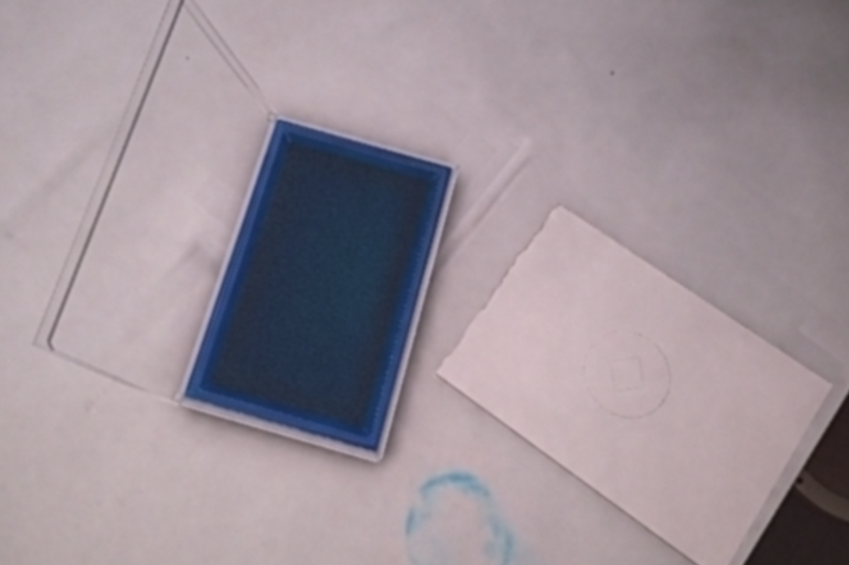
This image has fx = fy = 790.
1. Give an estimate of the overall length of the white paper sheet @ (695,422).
146 millimetres
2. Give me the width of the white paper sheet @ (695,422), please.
102 millimetres
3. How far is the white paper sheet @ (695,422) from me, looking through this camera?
349 millimetres
